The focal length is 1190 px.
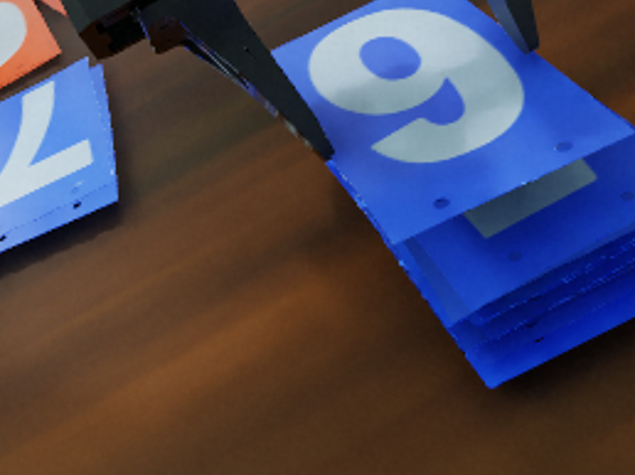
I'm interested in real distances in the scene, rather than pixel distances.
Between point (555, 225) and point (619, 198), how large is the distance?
2.0cm

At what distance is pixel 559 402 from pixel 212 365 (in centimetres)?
12.3

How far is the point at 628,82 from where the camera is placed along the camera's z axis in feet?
1.516

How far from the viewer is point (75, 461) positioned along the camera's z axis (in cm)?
41.3

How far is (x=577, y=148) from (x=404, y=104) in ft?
0.221

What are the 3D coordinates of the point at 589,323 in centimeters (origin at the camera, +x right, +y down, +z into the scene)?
(7.8, 2.4, 36.9)

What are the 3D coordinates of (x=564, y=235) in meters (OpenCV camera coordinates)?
(0.072, -0.001, 0.369)

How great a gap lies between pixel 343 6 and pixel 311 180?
13.6 cm

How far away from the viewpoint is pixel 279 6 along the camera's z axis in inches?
24.08

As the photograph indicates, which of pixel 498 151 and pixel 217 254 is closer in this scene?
pixel 498 151

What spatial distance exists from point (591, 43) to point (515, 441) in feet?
0.642

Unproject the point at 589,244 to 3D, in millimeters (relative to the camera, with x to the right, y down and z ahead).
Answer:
(78, 1, 363)

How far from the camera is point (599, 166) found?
15.25 inches

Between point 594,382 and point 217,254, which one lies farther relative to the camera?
point 217,254

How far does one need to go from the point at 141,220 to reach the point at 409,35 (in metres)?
0.145

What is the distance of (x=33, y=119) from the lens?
60.8 cm

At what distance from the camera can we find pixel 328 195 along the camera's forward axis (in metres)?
0.476

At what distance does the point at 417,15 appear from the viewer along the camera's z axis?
0.450 metres

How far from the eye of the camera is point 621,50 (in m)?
0.478

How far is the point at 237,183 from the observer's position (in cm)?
50.5
